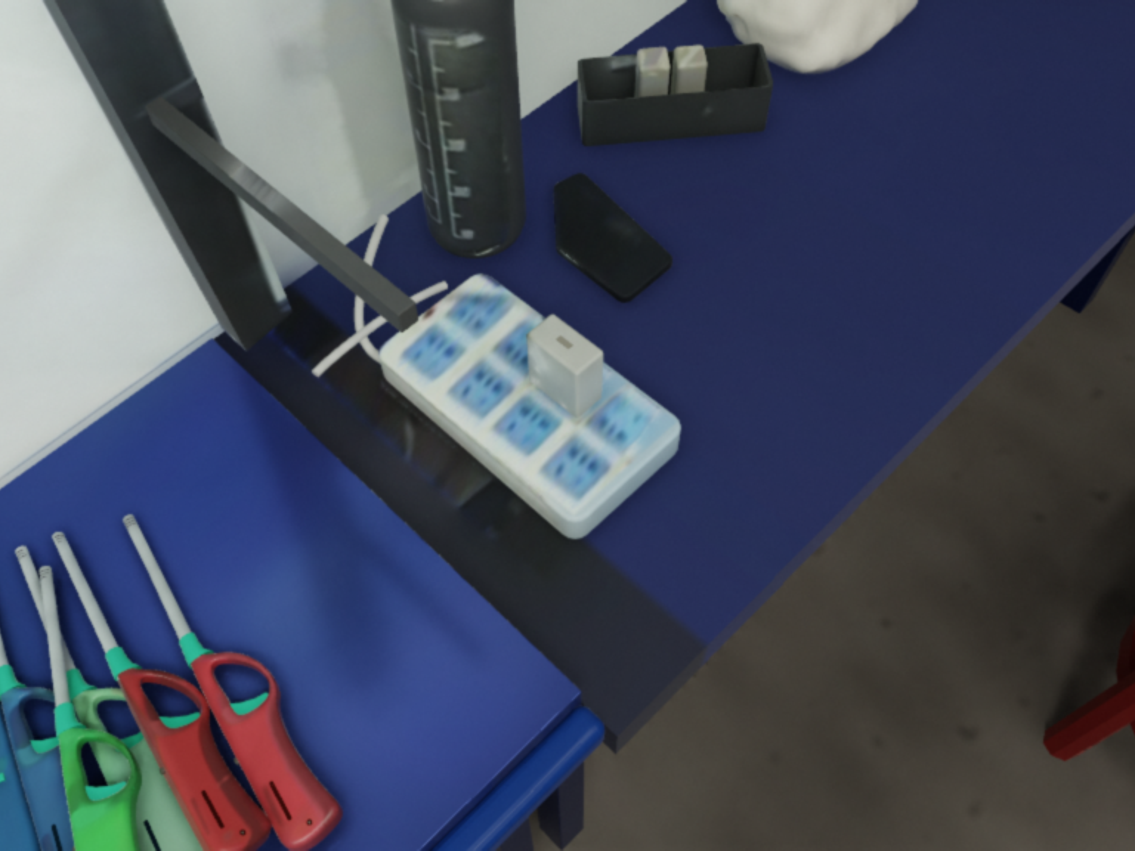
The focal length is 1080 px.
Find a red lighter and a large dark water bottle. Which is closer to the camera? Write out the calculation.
Red lighter: pixel (213, 789), depth ≈ 62.6 cm
Large dark water bottle: pixel (476, 186), depth ≈ 82.4 cm
Compare the depths: 62.6 < 82.4
Answer: red lighter
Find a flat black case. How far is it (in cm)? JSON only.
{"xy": [624, 262], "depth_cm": 87.1}
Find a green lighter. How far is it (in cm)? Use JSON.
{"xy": [116, 814], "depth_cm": 61.7}
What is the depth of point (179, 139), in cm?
63.0
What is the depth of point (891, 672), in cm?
142.3
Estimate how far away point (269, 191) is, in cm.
59.2
